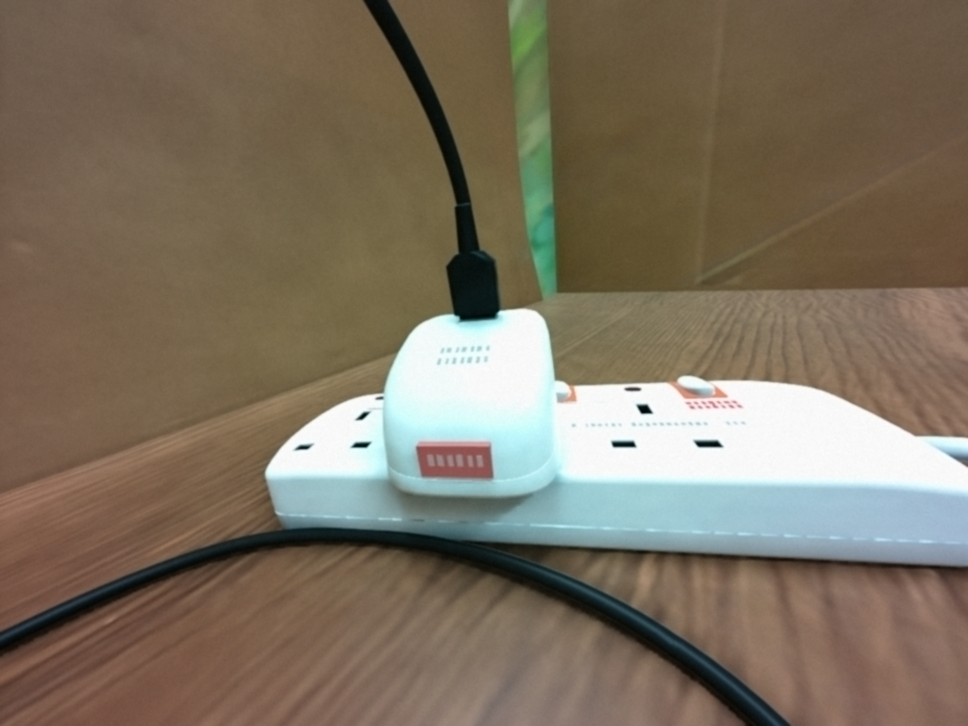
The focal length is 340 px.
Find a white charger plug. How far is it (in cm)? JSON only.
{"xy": [448, 435], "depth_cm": 8.3}
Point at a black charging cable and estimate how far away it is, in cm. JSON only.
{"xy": [527, 569], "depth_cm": 8.9}
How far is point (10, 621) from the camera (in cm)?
9.8
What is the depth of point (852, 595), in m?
0.080
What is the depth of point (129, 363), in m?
0.200
